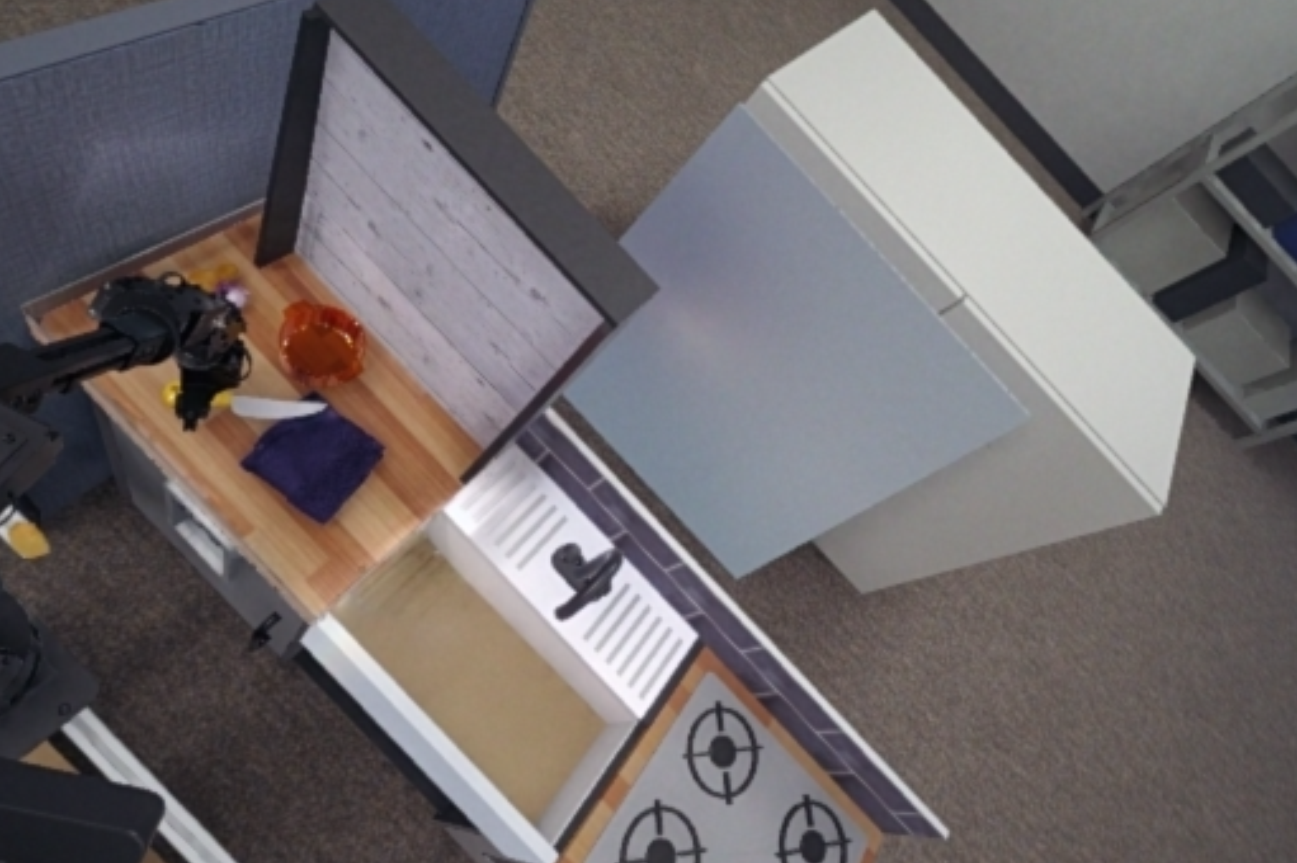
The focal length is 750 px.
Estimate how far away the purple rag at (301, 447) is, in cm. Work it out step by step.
Real size ≈ 10.8 cm
Edges: (271, 424), (355, 489)
Apparent size = √((355 − 271)² + (489 − 424)²) = 106 px
Depth = focal length × real size ÷ apparent size = 750 × 10.8 ÷ 106 = 76.4 cm
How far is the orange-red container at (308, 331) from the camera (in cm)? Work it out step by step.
Real size ≈ 9.4 cm
Edges: (322, 304), (322, 388)
Apparent size = 388 − 304 = 84 px
Depth = focal length × real size ÷ apparent size = 750 × 9.4 ÷ 84 = 83.9 cm
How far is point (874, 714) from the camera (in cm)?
159.5
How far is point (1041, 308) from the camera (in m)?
1.227
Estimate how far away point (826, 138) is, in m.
1.140
